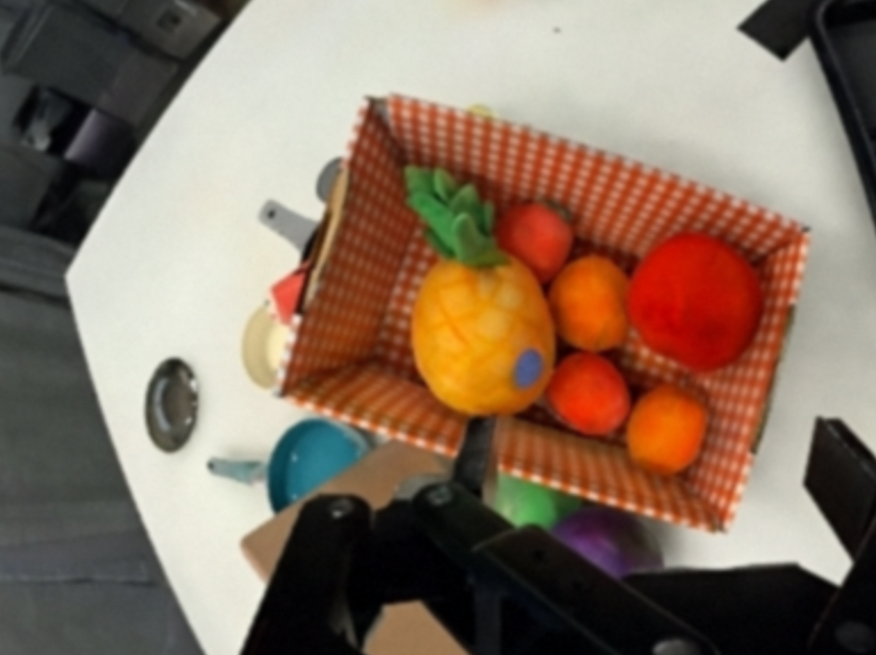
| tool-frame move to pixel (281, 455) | Left: 11 in, down: 7 in, forward: 12 in |
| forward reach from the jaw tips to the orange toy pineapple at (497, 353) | 6 in |
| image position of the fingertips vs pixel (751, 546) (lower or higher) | Higher |
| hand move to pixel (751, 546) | Right: 4 in, down: 7 in, forward: 7 in |
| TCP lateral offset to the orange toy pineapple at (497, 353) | Left: 2 in |
